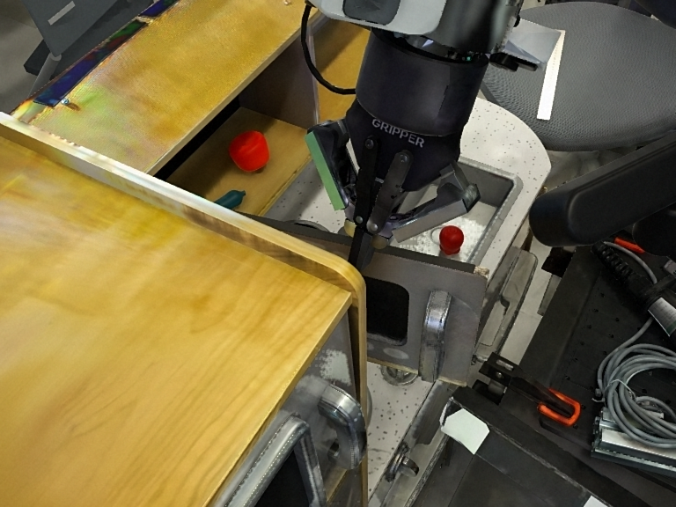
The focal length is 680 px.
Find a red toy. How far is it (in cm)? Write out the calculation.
Pixel: (450, 238)
Opposite edges: (451, 225), (451, 255)
Size in the image = 255 - 225 = 30 px
Real size: about 5.0 cm
Depth = focal length * real size / size in the image = 680 * 5.0 / 30 = 113.3 cm
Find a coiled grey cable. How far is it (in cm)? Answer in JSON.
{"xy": [625, 371], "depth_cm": 70.9}
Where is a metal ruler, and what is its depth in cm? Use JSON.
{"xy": [551, 88], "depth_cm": 143.7}
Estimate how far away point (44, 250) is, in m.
0.509
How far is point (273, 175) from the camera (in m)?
0.829
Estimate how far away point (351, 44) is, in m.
0.994
